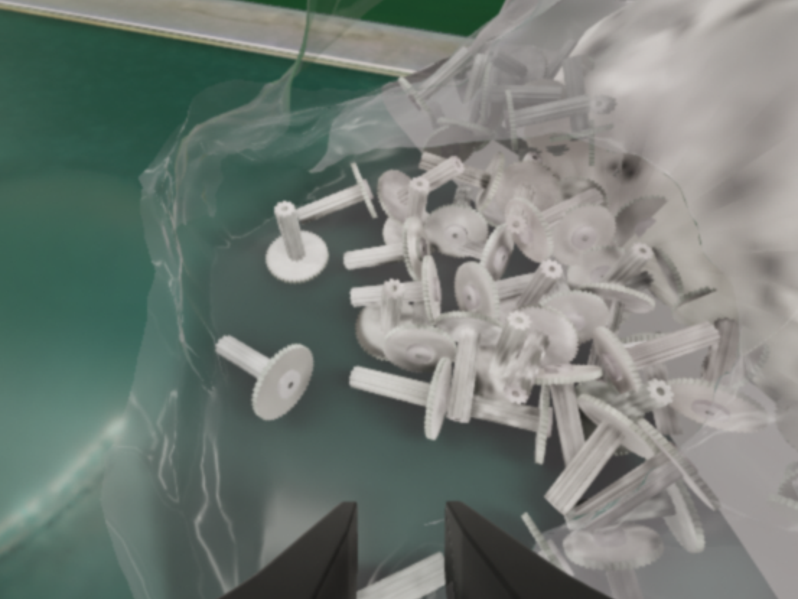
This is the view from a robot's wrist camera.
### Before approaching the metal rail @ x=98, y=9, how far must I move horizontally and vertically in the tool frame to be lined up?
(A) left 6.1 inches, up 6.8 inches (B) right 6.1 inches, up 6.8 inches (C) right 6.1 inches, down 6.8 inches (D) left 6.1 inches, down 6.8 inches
A

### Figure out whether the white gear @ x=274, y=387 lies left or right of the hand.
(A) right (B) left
B

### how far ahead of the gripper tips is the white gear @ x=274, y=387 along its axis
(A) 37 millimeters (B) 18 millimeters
A

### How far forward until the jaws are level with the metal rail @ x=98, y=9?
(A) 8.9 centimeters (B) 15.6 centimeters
B

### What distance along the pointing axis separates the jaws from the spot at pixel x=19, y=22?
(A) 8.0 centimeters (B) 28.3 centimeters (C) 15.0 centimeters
C

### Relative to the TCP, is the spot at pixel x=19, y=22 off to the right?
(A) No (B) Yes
A

